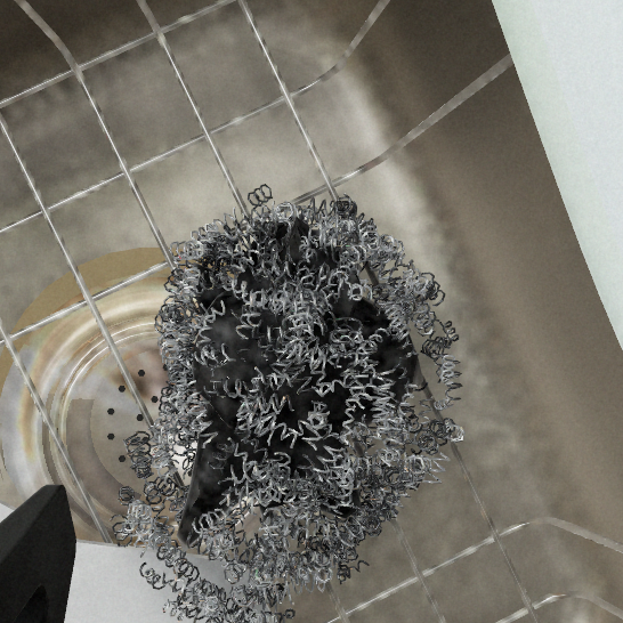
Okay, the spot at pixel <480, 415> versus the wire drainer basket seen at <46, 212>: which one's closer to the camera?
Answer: wire drainer basket seen at <46, 212>
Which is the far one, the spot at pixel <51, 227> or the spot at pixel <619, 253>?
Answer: spot at pixel <51, 227>
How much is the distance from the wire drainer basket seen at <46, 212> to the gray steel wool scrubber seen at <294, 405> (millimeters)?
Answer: 86
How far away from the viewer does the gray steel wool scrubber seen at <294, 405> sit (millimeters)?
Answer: 188
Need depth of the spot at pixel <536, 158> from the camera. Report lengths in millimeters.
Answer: 195
